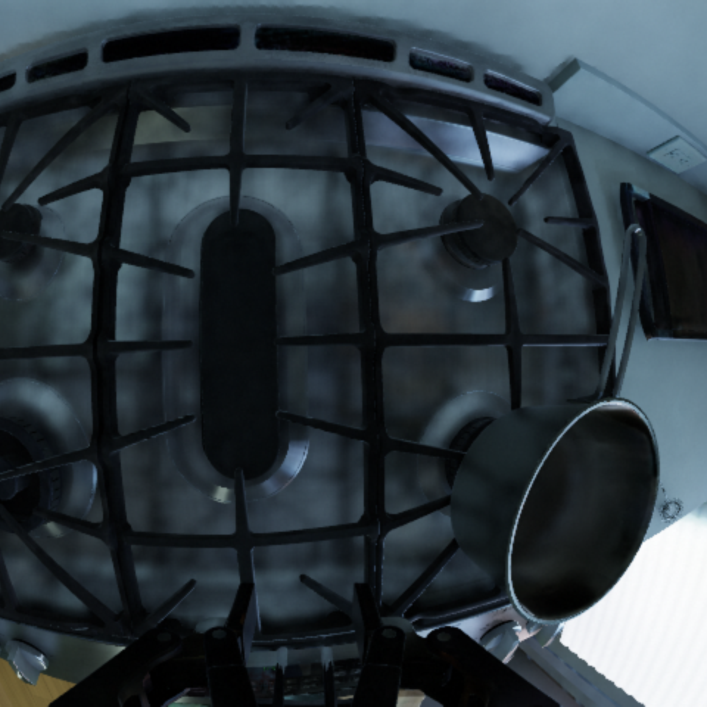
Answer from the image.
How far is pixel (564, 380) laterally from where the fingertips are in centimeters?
Approximately 29.9 cm right.
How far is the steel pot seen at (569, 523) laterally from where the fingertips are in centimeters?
Roughly 25.4 cm right.
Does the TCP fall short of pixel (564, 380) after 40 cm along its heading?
No
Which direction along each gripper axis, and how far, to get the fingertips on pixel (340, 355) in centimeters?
To get to pixel (340, 355): 3.3 cm right, 12.0 cm up and 20.4 cm forward.
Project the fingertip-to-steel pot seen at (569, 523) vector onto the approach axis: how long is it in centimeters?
Roughly 13.6 cm.
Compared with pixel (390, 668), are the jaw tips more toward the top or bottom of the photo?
The jaw tips are nearer the top of the photo than pixel (390, 668).
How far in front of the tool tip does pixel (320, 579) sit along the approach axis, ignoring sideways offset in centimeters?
Approx. 18.6 cm.
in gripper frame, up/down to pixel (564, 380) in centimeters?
Approximately 9.1 cm up.
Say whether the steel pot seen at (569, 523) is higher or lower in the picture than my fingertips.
In the picture, the steel pot seen at (569, 523) appears higher than the fingertips.
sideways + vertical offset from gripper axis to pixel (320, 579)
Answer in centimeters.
The sideways and vertical offset from the gripper's axis to pixel (320, 579) is 1.4 cm right and 10.1 cm down.
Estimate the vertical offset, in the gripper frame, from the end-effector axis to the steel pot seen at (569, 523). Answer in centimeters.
For the arm to point straight at the steel pot seen at (569, 523), its up/down shift in the tool frame is 4.6 cm down.
